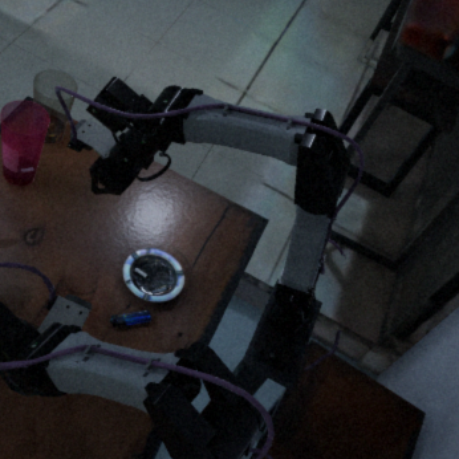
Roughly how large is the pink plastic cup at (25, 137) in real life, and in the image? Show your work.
True size: about 16.6 cm
Opposite edges: (25, 101), (25, 185)
Size in pixels = 185 - 101 = 84 px
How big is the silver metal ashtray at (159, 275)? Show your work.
True size: about 11.7 cm
Opposite edges: (123, 275), (184, 275)
Size in pixels = 184 - 123 = 61 px
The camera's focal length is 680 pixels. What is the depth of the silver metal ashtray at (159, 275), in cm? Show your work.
Depth = focal length * true size / size in pixels = 680 * 11.7 / 61 = 130.4 cm
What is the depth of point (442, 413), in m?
1.637
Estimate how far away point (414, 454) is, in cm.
166.9
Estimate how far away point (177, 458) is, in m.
0.712
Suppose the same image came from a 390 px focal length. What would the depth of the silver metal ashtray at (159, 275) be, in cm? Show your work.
Depth = focal length * true size / size in pixels = 390 * 11.7 / 61 = 74.8 cm
